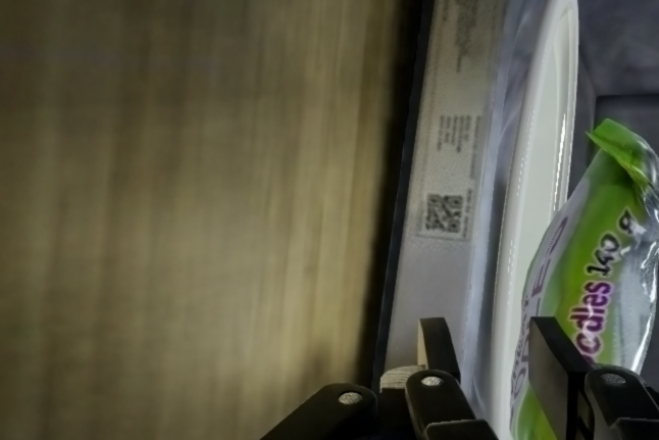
finger-to-spot at (231, 245) gap (inches): 3.4
gap fingertips the spot at (522, 29) (inches): 6.8
